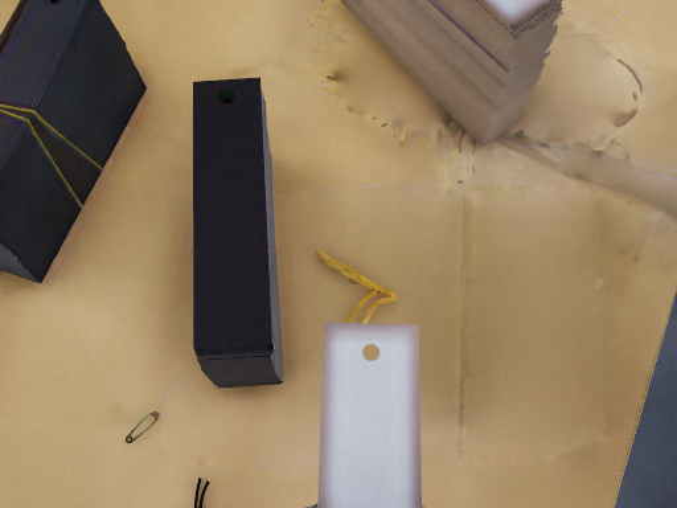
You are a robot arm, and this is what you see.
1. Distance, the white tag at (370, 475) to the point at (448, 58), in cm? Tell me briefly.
From the white tag at (370, 475) to the point at (448, 58) it is 23.9 cm.
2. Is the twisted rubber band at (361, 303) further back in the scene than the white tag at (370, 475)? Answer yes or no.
Yes
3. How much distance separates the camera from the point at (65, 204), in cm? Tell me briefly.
The point at (65, 204) is at a depth of 39.2 cm.
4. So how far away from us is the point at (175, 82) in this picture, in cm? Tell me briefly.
In this image, the depth of the point at (175, 82) is roughly 44.0 cm.
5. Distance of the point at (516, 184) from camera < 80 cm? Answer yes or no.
Yes
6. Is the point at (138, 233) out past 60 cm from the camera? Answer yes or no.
No
